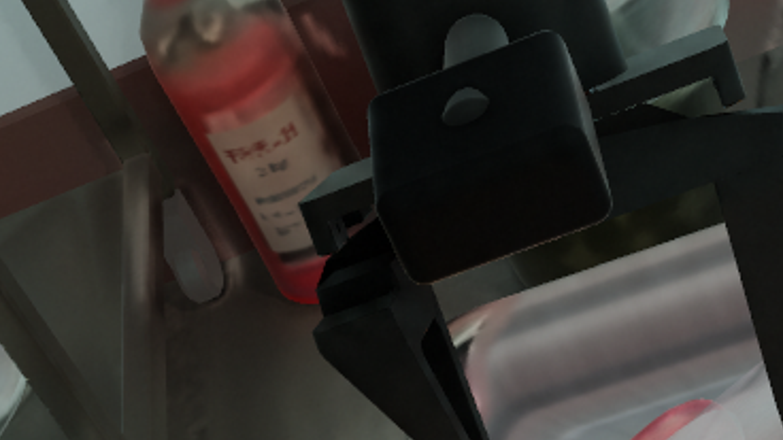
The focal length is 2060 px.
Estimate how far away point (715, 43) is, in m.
0.451
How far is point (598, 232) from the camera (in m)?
1.439
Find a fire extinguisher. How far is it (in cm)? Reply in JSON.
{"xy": [213, 79], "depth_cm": 150.3}
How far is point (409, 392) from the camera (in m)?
0.484
